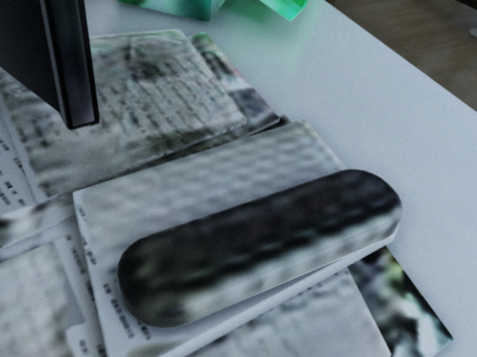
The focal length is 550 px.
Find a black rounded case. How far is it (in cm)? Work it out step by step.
Pixel: (233, 249)
Opposite edges: (244, 202), (274, 287)
Size in pixels = √((274 − 244)² + (287 − 202)²) = 90 px
Actual size ≈ 4.0 cm
Distance from the camera = focal length × actual size / size in pixels = 550 × 4.0 / 90 = 24.4 cm
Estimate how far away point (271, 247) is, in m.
0.226
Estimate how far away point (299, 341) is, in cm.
22.1
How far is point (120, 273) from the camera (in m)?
0.208
